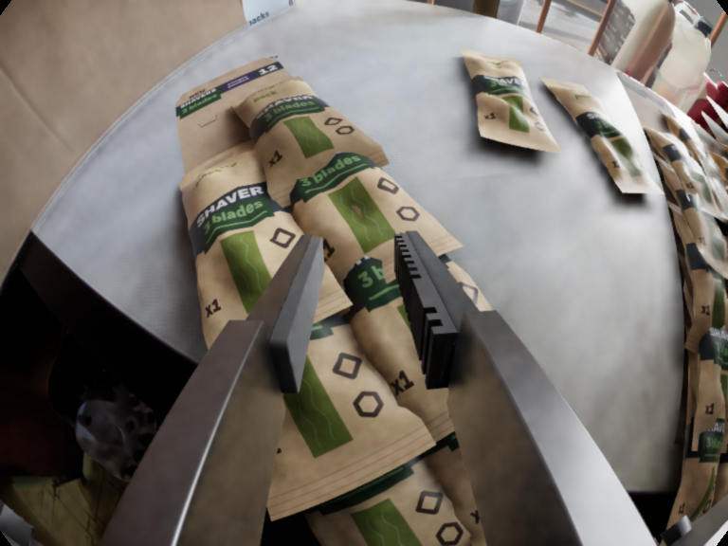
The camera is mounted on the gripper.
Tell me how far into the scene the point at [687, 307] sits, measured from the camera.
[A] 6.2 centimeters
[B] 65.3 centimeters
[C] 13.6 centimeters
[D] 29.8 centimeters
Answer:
[C] 13.6 centimeters
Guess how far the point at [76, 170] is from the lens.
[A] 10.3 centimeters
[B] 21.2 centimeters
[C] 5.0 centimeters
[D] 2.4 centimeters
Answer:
[B] 21.2 centimeters
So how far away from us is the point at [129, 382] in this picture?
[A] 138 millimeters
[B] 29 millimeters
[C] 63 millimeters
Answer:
[A] 138 millimeters
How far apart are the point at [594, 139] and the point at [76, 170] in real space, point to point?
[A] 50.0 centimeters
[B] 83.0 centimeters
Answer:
[A] 50.0 centimeters
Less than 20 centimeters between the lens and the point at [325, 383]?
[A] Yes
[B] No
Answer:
[A] Yes
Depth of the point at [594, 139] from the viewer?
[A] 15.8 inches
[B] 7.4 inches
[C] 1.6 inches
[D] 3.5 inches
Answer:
[B] 7.4 inches
